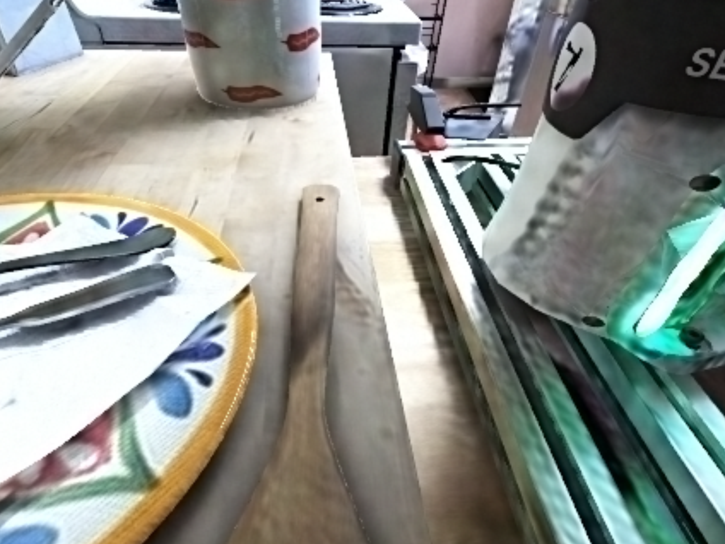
Tell me how far into the scene the point at (450, 199) sits, measured from the camera. (Unit: millimeters) Use a full sentence. The depth of the point at (450, 199) is 389 mm.
how far the point at (450, 199) from the point at (536, 399)
(Unit: millimeters) Use a full sentence. The vector from the point at (450, 199) to the point at (536, 399) has a length of 207 mm.
Let me know the depth of the point at (313, 65). (Unit: millimeters) Use a full sentence. The distance from the camera to the point at (313, 65) is 474 mm.
Range to the point at (397, 190)? (Unit: millimeters) Use a full sentence. The point at (397, 190) appears at a camera distance of 477 mm.
How far does the point at (322, 173) sit from the point at (50, 529)? (Unit: millimeters) Use a full sentence. distance from the point at (50, 529) to the point at (322, 173) is roughly 291 mm
For this image, is the camera closer to the point at (322, 173) or not, when compared with the point at (282, 342)? No
Checking: how far is the point at (50, 529) from my camera right now? (Unit: millimeters) Use a full sentence. The point at (50, 529) sits 108 mm from the camera.
